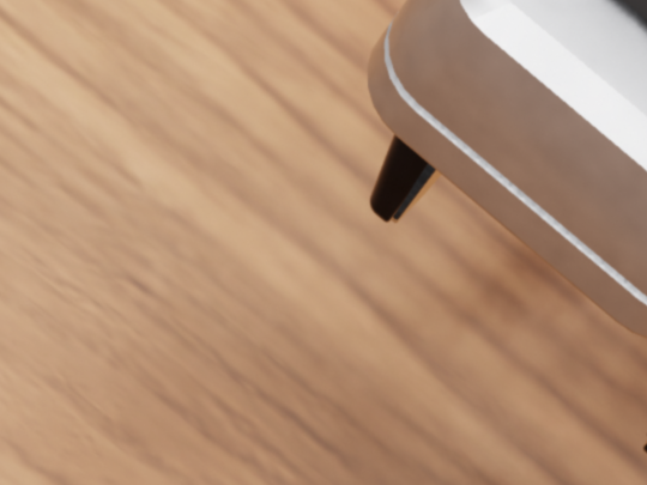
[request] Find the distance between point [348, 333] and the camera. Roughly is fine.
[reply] Point [348, 333] is at a depth of 55 centimeters.
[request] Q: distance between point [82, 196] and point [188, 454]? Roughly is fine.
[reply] As the crow flies, point [82, 196] to point [188, 454] is 4 centimeters.
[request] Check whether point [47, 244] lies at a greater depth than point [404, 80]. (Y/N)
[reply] Y
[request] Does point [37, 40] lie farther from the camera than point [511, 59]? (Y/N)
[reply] Y
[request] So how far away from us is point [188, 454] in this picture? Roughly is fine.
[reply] From the viewpoint of this photo, point [188, 454] is 54 centimeters away.
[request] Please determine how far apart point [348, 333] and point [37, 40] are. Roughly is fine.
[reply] The segment joining point [348, 333] and point [37, 40] has a length of 6 centimeters.
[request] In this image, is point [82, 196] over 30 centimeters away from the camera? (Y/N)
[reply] Y
